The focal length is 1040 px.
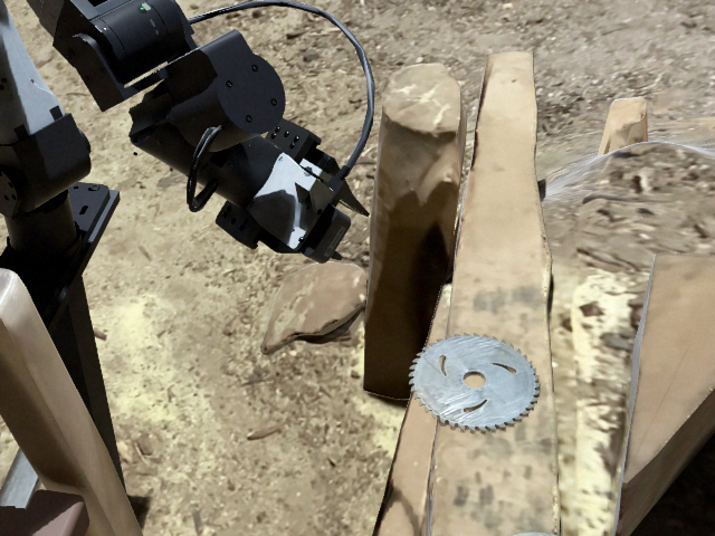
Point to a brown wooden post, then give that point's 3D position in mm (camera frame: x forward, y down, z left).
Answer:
(417,109), at (1223, -186, -70)

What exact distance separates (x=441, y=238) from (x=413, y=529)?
0.39 meters

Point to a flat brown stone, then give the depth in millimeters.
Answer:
(301, 298), 1542 millimeters

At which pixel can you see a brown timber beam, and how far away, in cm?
(497, 485), 82.9 cm

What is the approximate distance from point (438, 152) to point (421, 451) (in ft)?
1.16

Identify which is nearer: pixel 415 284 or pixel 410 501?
pixel 410 501

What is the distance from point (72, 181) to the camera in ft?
3.10

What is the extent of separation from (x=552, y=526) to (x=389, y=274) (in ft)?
1.84

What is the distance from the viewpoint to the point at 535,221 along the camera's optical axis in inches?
42.34

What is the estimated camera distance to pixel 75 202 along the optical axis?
3.503 feet

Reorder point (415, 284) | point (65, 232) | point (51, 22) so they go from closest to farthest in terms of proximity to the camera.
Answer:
point (51, 22)
point (65, 232)
point (415, 284)

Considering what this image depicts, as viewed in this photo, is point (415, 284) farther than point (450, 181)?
Yes

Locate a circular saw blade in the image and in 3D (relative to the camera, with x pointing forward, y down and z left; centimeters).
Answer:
(446, 398), at (89.2, 11.2, -7.6)

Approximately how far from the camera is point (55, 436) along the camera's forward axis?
874mm

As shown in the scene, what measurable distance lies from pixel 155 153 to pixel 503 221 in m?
0.43

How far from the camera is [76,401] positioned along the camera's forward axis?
2.945 ft

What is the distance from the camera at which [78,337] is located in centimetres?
108.4

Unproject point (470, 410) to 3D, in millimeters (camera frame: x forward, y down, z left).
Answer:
(887, 121, -97)

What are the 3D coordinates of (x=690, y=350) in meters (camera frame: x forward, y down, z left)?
(0.827, 0.065, -0.265)

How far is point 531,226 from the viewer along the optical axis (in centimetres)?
107.0

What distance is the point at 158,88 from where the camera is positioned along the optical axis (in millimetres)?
770
